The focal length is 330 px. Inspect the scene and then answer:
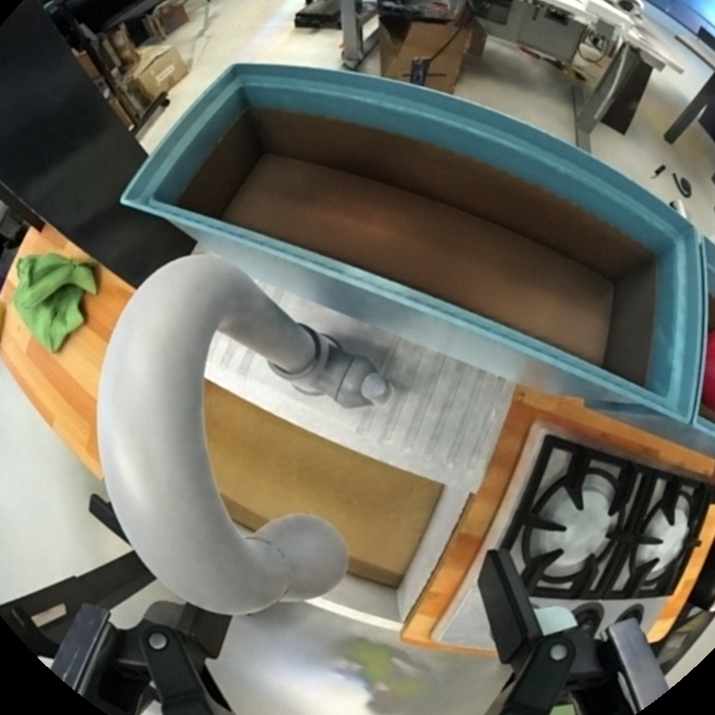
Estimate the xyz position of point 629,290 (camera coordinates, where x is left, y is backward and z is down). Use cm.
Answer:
(-15.0, -13.3, -3.2)

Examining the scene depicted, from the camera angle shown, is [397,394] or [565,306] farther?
[397,394]

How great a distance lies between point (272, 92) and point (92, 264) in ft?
1.022

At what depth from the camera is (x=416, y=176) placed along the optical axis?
15.0 cm

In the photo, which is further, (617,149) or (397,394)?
(617,149)

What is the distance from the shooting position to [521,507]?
0.702 feet

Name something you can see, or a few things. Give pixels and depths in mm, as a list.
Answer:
- teal planter box (322,210): 165 mm
- gray faucet (154,479): 39 mm
- tap lever (352,393): 195 mm
- green towel (37,294): 229 mm

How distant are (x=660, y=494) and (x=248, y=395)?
408mm

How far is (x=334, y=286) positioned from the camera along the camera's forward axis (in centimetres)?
13.6

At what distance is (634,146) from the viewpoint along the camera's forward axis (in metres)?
0.907

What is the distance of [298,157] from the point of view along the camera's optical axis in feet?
0.554

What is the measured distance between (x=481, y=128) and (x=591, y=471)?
0.873 ft

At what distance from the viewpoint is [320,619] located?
730 mm

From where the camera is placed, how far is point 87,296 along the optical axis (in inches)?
11.21

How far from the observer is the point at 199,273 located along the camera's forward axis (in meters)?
0.061

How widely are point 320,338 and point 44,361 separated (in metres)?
0.383

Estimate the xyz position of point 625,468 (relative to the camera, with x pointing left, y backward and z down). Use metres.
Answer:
(-0.233, -0.210, 0.107)
